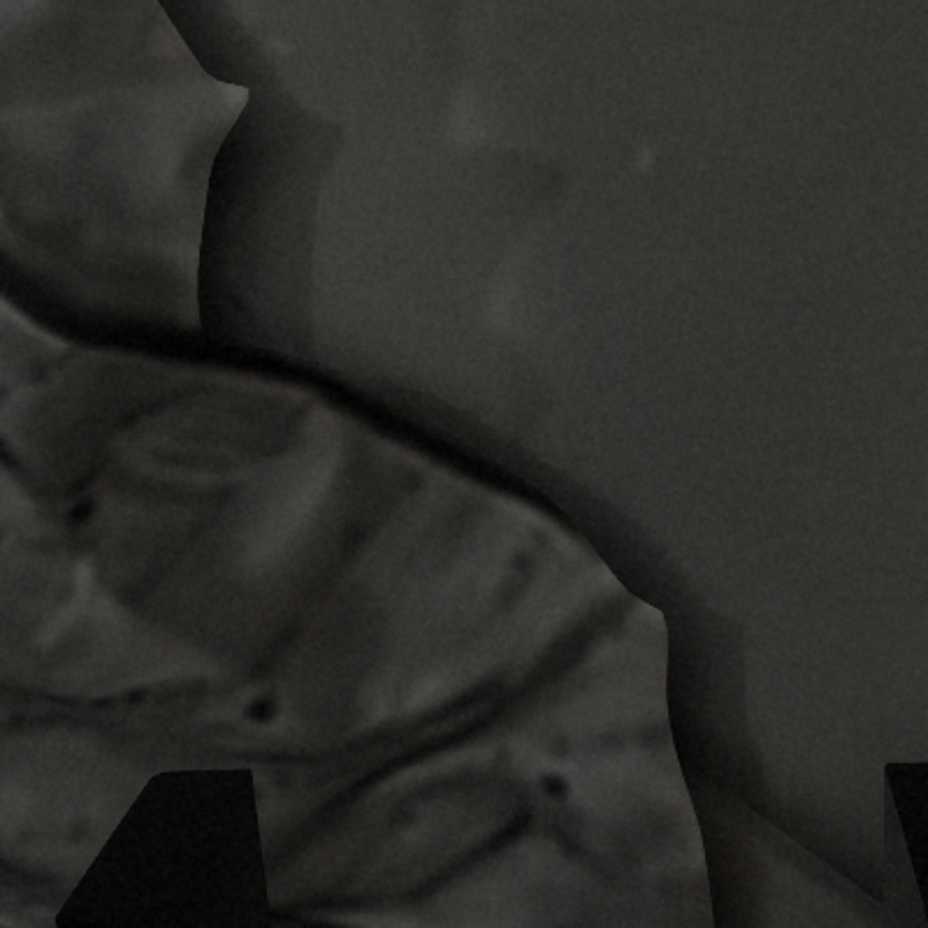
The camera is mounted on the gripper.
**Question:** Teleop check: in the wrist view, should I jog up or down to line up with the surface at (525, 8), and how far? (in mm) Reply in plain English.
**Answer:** 56 mm up relative to the gripper axis.

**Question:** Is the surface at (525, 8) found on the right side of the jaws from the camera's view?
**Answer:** nope

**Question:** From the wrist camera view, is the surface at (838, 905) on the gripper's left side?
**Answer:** nope

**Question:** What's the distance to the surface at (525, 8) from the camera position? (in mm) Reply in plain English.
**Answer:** Roughly 216 mm.

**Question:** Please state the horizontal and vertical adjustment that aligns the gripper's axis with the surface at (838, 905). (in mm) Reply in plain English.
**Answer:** Move 24 mm right and 23 mm down.

